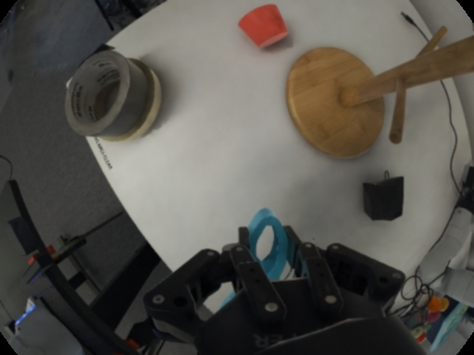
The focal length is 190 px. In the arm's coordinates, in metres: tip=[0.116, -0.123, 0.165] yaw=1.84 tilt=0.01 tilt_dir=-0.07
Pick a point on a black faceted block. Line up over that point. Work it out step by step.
Black faceted block: pixel (385, 198)
Where the gripper would land: (253, 206)
Error right in the image ≈ 0.177 m
Error up in the image ≈ 0.019 m
Image right, in the arm's axes = (cos(yaw), sin(yaw)) = (cos(1.84), sin(1.84)) = (-0.266, 0.964)
Image up, in the arm's axes = (-sin(yaw), cos(yaw)) = (-0.964, -0.266)
Move = error right × image right + error up × image up = 0.177 × (-0.266, 0.964) + 0.019 × (-0.964, -0.266) = (-0.065, 0.166) m
Target = tip + move = (0.116, -0.123) + (-0.065, 0.166) = (0.051, 0.043) m
Distance to move = √((-0.065)² + 0.166²) = 0.178 m
Already lined up (within 0.02 m)? 0.178 ≥ 0.02, so no
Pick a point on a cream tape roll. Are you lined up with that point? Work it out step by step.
Cream tape roll: pixel (153, 105)
Where the gripper would land: (253, 206)
Error right in the image ≈ -0.126 m
Error up in the image ≈ 0.131 m
Image right, in the arm's axes = (cos(yaw), sin(yaw)) = (cos(1.84), sin(1.84)) = (-0.266, 0.964)
Image up, in the arm's axes = (-sin(yaw), cos(yaw)) = (-0.964, -0.266)
Move = error right × image right + error up × image up = -0.126 × (-0.266, 0.964) + 0.131 × (-0.964, -0.266) = (-0.093, -0.156) m
Target = tip + move = (0.116, -0.123) + (-0.093, -0.156) = (0.023, -0.279) m
Distance to move = √((-0.093)² + (-0.156)²) = 0.182 m
Lined up (within 0.02 m)? 0.182 ≥ 0.02, so no
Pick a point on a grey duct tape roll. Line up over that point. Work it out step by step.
Grey duct tape roll: pixel (79, 86)
Where the gripper would land: (253, 206)
Error right in the image ≈ -0.217 m
Error up in the image ≈ 0.161 m
Image right, in the arm's axes = (cos(yaw), sin(yaw)) = (cos(1.84), sin(1.84)) = (-0.266, 0.964)
Image up, in the arm's axes = (-sin(yaw), cos(yaw)) = (-0.964, -0.266)
Move = error right × image right + error up × image up = -0.217 × (-0.266, 0.964) + 0.161 × (-0.964, -0.266) = (-0.097, -0.252) m
Target = tip + move = (0.116, -0.123) + (-0.097, -0.252) = (0.019, -0.375) m
Distance to move = √((-0.097)² + (-0.252)²) = 0.270 m
Already lined up (within 0.02 m)? 0.270 ≥ 0.02, so no
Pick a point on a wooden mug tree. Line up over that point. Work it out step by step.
Wooden mug tree: pixel (332, 85)
Where the gripper would land: (253, 206)
Error right in the image ≈ 0.106 m
Error up in the image ≈ 0.166 m
Image right, in the arm's axes = (cos(yaw), sin(yaw)) = (cos(1.84), sin(1.84)) = (-0.266, 0.964)
Image up, in the arm's axes = (-sin(yaw), cos(yaw)) = (-0.964, -0.266)
Move = error right × image right + error up × image up = 0.106 × (-0.266, 0.964) + 0.166 × (-0.964, -0.266) = (-0.188, 0.058) m
Target = tip + move = (0.116, -0.123) + (-0.188, 0.058) = (-0.072, -0.065) m
Distance to move = √((-0.188)² + 0.058²) = 0.197 m
Already lined up (within 0.02 m)? 0.197 ≥ 0.02, so no
